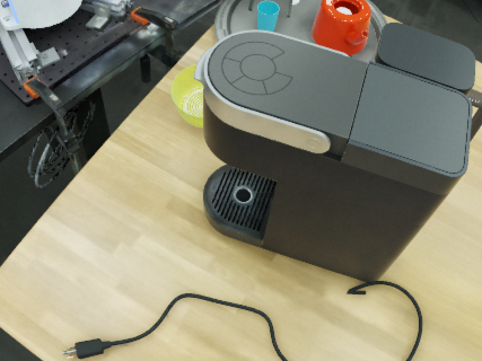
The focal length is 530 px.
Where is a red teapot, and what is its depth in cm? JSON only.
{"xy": [338, 26], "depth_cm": 93.2}
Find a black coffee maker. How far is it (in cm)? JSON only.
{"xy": [303, 160], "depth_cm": 55.9}
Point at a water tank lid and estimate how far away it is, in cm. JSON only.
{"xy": [459, 63], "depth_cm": 57.6}
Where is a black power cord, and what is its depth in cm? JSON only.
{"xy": [84, 353], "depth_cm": 66.9}
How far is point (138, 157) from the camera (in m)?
0.852
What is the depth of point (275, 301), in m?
0.739
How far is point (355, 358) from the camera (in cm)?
70.0
